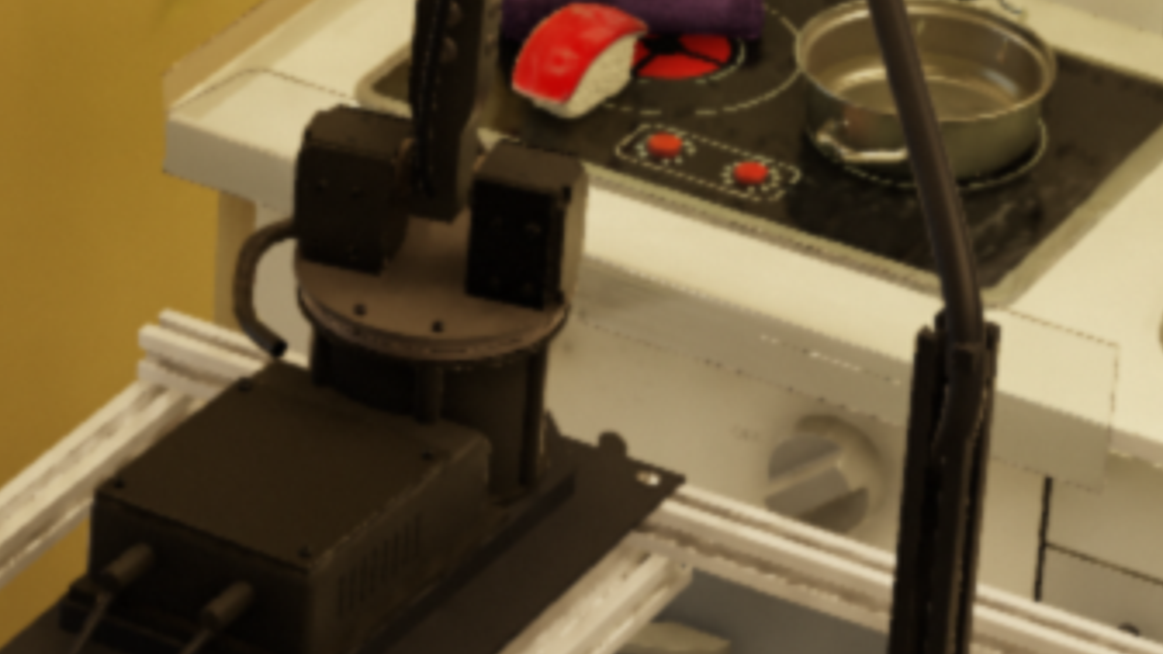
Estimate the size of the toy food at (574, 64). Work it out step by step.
Physical size ~ 4.6 cm
Opposite edges: (550, 113), (603, 7)
Apparent size = sqrt((603 - 550)**2 + (113 - 7)**2) = 119 px
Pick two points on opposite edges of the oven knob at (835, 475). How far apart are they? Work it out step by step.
Physical size ~ 4.6 cm
Opposite edges: (772, 454), (888, 493)
Apparent size = sqrt((888 - 772)**2 + (493 - 454)**2) = 122 px
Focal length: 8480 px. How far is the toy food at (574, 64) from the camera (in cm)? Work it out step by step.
Depth = focal length * physical size / apparent size = 8480 * 4.6 / 119 = 327.8 cm
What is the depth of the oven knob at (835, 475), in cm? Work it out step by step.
Depth = focal length * physical size / apparent size = 8480 * 4.6 / 122 = 319.7 cm
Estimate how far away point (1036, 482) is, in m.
3.088
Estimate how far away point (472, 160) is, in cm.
293.2
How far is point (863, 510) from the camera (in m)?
3.114
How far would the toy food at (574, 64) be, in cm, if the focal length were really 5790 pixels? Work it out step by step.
Depth = focal length * physical size / apparent size = 5790 * 4.6 / 119 = 223.8 cm
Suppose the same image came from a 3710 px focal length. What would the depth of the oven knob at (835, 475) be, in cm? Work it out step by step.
Depth = focal length * physical size / apparent size = 3710 * 4.6 / 122 = 139.9 cm
